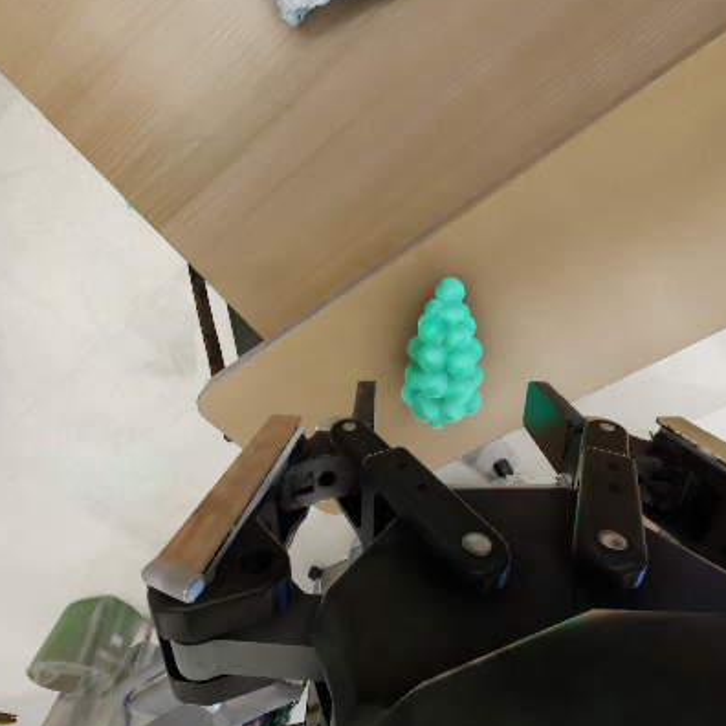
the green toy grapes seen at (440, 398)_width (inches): 1.5
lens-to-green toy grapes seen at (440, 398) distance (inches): 8.1
